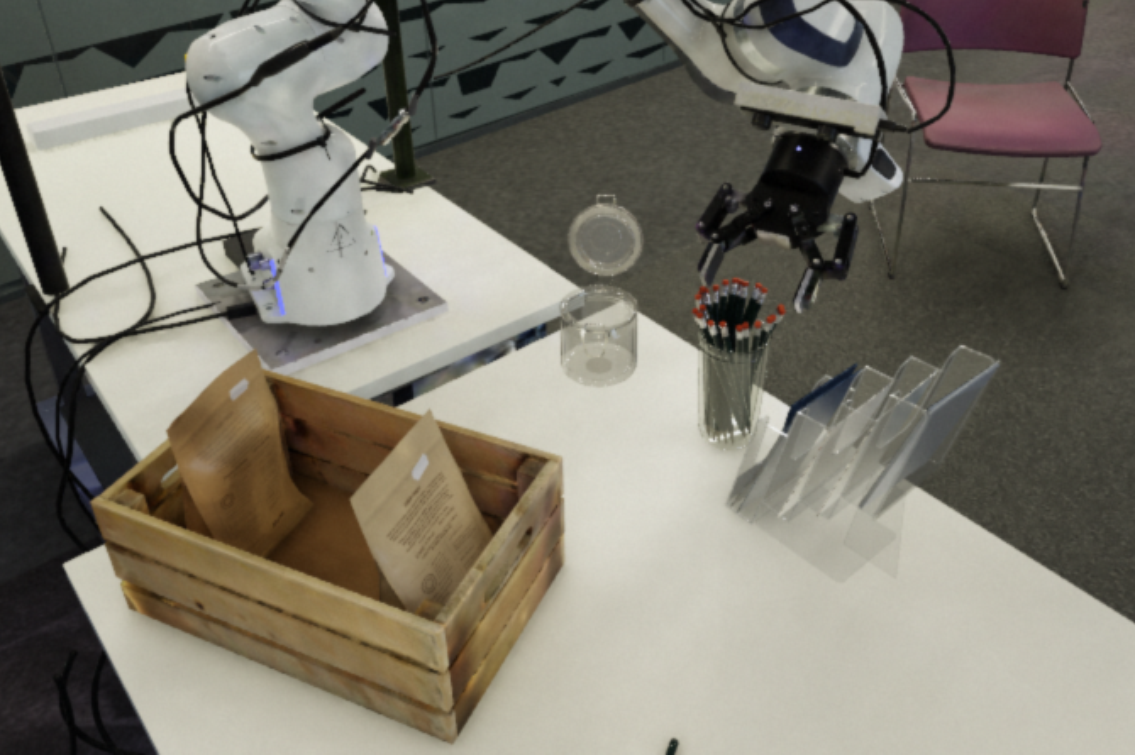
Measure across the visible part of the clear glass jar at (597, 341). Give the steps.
Real span ≈ 12.8 cm
Endpoints: (596, 387), (599, 286)
Span in the image = sqrt((599 - 596)^2 + (387 - 286)^2) = 101 px
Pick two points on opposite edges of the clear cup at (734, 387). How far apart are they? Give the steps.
Real span ≈ 7.1 cm
Endpoints: (698, 387), (763, 387)
Span in the image = 763 - 698 = 65 px
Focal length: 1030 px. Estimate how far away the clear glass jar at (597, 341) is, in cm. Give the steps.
Depth = focal length * real span / span in the image = 1030 * 12.8 / 101 = 130.5 cm
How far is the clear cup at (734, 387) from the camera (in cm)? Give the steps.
Depth = focal length * real span / span in the image = 1030 * 7.1 / 65 = 112.5 cm
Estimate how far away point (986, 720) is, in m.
0.868
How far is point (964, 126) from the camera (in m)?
2.613
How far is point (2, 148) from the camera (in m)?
1.302
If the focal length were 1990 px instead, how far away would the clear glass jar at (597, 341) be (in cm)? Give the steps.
Depth = focal length * real span / span in the image = 1990 * 12.8 / 101 = 252.2 cm
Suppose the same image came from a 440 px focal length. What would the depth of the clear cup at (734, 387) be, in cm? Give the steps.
Depth = focal length * real span / span in the image = 440 * 7.1 / 65 = 48.1 cm
